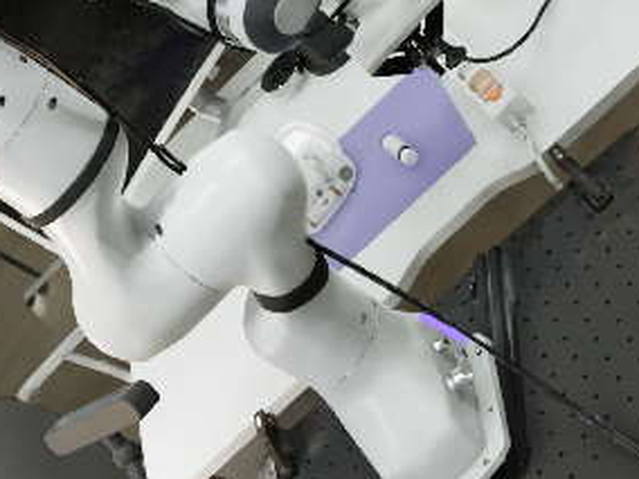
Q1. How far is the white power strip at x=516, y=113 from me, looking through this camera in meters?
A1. about 1.53 meters

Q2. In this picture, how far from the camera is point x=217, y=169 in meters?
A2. about 1.05 meters

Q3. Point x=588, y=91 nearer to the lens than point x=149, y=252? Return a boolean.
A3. false

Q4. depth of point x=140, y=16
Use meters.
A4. about 1.99 meters

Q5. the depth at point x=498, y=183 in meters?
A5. about 1.53 meters

